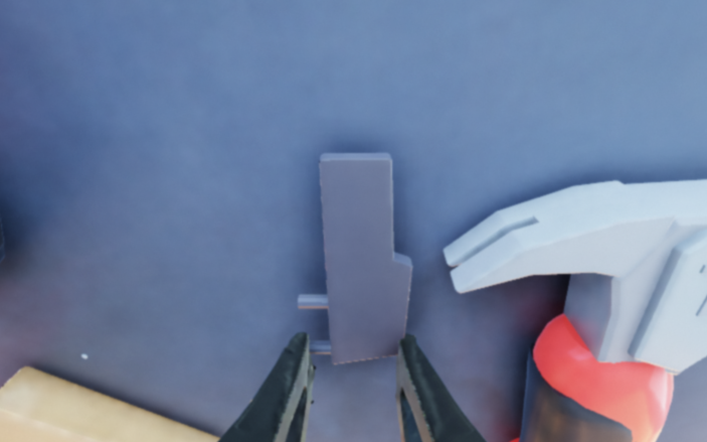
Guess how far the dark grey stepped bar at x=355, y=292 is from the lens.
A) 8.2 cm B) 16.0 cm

A) 8.2 cm

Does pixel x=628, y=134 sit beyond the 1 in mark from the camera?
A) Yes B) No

A) Yes

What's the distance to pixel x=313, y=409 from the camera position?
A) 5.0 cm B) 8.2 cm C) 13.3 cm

C) 13.3 cm

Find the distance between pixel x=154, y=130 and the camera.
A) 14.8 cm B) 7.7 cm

B) 7.7 cm

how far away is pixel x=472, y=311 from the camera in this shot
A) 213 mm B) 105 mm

B) 105 mm

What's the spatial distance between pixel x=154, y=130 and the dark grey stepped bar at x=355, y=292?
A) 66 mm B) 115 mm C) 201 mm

A) 66 mm

